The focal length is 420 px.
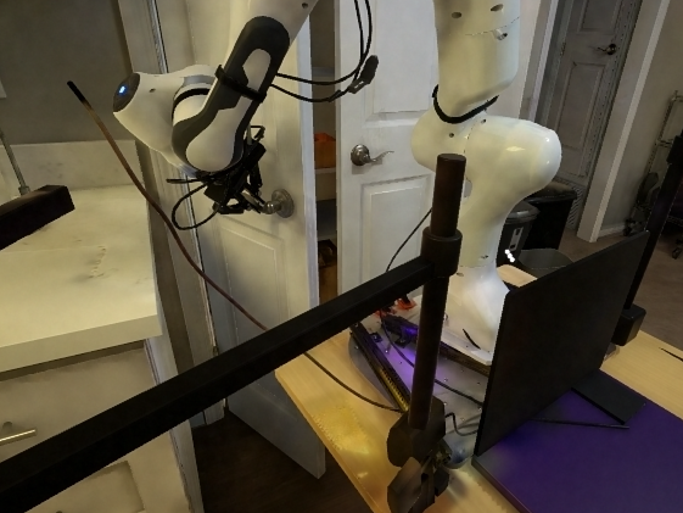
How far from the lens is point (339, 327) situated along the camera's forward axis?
0.337 metres

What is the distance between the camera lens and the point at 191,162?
26.05 inches

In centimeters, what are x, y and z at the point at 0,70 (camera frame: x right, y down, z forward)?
(-71.7, -39.5, 99.2)

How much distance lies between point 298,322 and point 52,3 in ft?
3.429

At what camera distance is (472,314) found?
722mm

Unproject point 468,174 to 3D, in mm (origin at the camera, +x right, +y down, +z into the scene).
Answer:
(205, -130, 665)

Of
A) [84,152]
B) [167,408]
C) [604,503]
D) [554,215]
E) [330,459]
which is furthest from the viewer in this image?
[554,215]

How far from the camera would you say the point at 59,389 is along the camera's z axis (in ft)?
2.141

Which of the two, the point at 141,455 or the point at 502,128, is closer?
the point at 502,128

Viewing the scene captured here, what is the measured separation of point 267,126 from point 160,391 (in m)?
0.758

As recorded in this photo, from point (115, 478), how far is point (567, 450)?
750mm

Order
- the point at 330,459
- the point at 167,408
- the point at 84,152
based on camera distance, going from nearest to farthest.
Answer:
the point at 167,408 < the point at 84,152 < the point at 330,459

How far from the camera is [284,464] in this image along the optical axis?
1.436m

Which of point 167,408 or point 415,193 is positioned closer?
point 167,408

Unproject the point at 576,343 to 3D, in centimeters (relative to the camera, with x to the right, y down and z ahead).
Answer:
(36.0, 13.2, 61.1)

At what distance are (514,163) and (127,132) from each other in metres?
0.957

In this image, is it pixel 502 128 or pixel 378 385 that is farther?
pixel 378 385

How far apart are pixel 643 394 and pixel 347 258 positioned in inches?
38.82

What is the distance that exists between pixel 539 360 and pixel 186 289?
1075 mm

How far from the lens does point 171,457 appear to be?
789 millimetres

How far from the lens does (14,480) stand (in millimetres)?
215

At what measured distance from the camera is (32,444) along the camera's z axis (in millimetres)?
674

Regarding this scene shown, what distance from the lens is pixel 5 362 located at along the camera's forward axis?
592 millimetres
